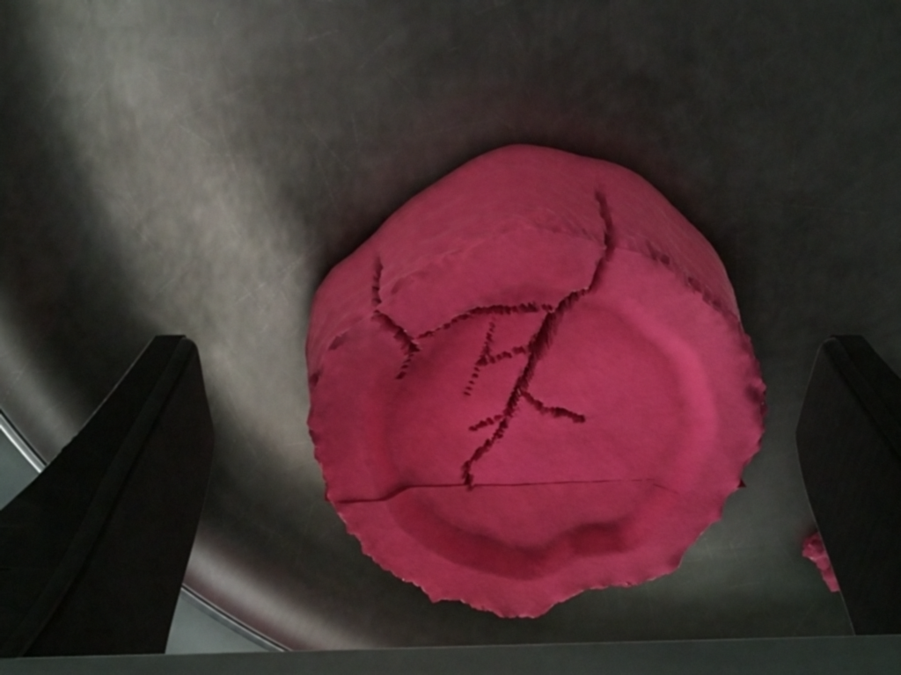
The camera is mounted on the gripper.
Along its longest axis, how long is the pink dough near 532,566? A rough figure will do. 5cm
